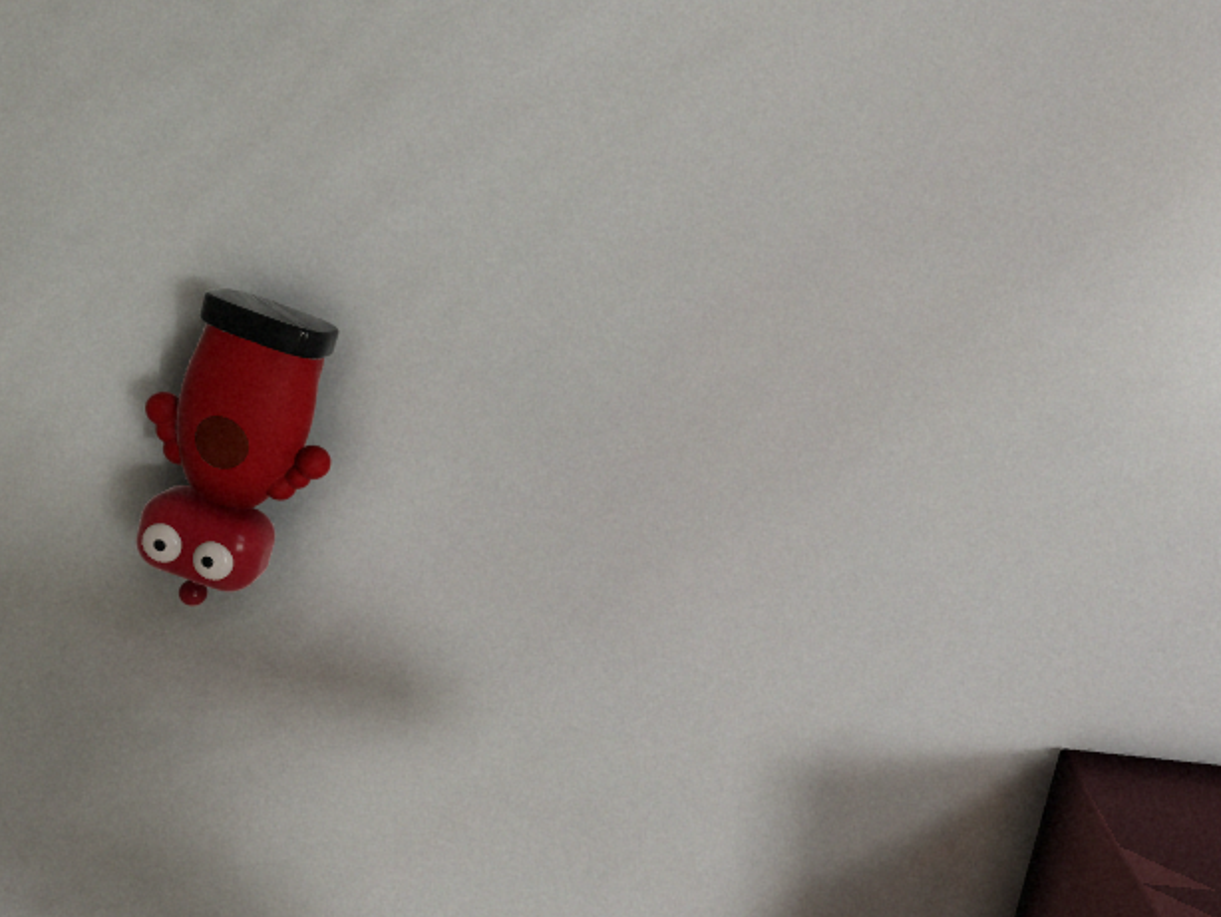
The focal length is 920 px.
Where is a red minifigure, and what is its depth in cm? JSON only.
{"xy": [251, 420], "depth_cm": 11.9}
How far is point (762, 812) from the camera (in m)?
0.148
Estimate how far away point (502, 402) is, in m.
0.130
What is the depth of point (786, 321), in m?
0.123
